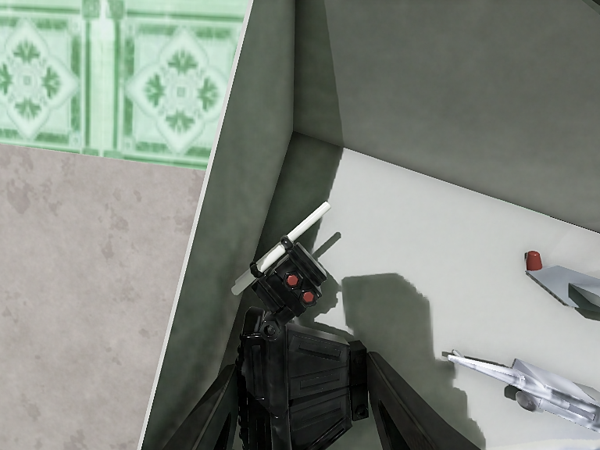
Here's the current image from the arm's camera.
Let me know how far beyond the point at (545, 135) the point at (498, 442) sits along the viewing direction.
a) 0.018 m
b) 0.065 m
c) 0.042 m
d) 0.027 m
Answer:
c)
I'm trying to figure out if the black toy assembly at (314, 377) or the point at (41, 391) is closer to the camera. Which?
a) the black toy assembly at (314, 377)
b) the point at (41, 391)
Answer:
a)
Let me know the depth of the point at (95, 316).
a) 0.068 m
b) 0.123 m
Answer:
b)
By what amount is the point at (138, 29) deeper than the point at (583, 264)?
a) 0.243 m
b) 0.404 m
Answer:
a)
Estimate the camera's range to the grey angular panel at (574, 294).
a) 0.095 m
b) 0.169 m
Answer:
a)
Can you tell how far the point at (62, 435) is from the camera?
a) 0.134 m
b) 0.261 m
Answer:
a)
